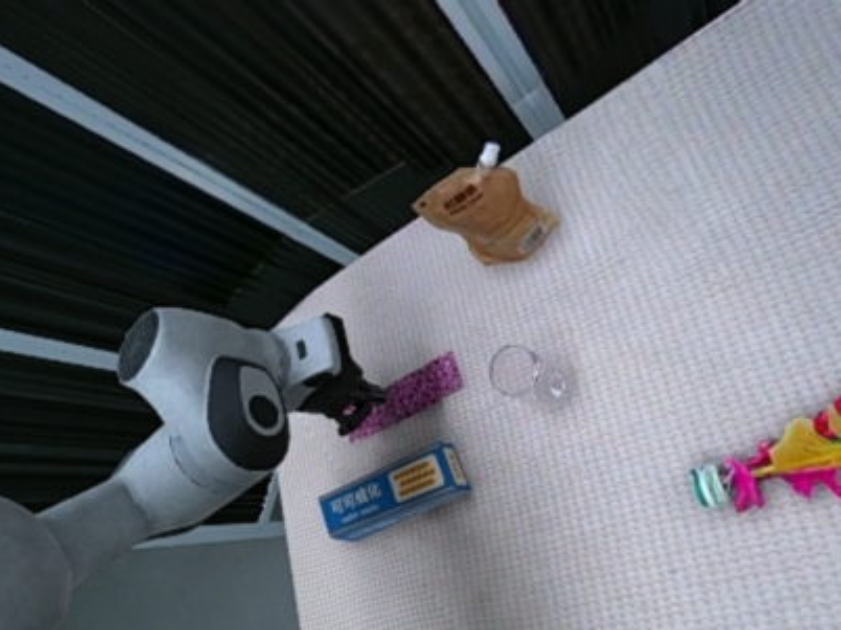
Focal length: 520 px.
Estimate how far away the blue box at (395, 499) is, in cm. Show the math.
Physical size ≈ 7.3 cm
Opposite edges: (381, 469), (405, 520)
Apparent size = √((405 − 381)² + (520 − 469)²) = 56 px
Distance from the camera = focal length × physical size / apparent size = 520 × 7.3 / 56 = 67.8 cm
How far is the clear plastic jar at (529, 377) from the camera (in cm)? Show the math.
Physical size ≈ 5.3 cm
Opposite edges: (518, 400), (541, 354)
Apparent size = √((541 − 518)² + (400 − 354)²) = 51 px
Distance from the camera = focal length × physical size / apparent size = 520 × 5.3 / 51 = 54.0 cm
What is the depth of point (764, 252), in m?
0.514
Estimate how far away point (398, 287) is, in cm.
78.1
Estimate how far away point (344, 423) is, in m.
0.638
